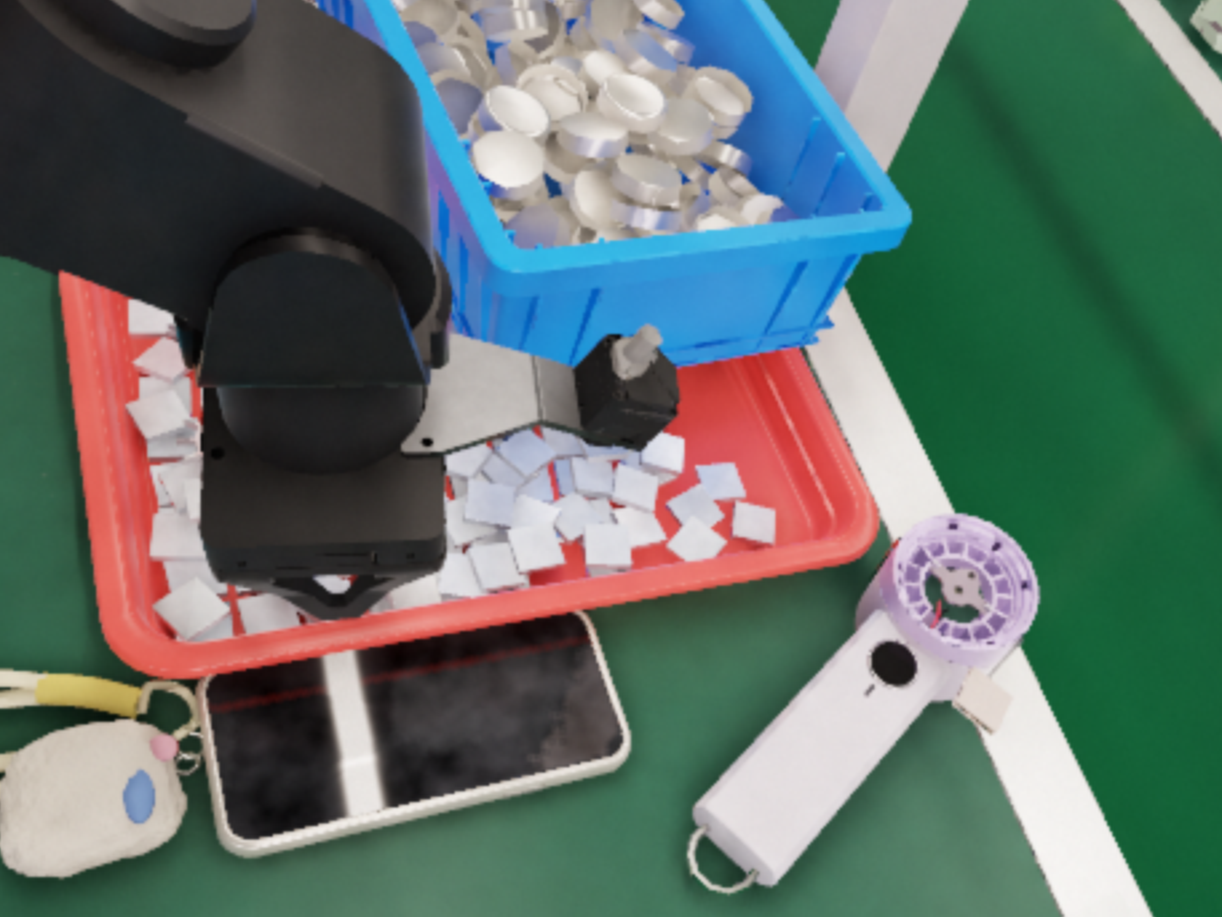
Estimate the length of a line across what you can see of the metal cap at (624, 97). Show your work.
Actual size ≈ 3.2 cm
Opposite edges: (601, 86), (665, 118)
Size in pixels = √((665 - 601)² + (118 - 86)²) = 72 px
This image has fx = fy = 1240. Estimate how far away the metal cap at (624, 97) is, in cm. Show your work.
Depth = focal length × actual size / size in pixels = 1240 × 3.2 / 72 = 55.1 cm
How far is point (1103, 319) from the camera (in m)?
0.756
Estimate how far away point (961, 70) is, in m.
0.877
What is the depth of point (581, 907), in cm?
45.4
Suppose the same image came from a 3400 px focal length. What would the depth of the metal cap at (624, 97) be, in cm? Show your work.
Depth = focal length × actual size / size in pixels = 3400 × 3.2 / 72 = 151.1 cm
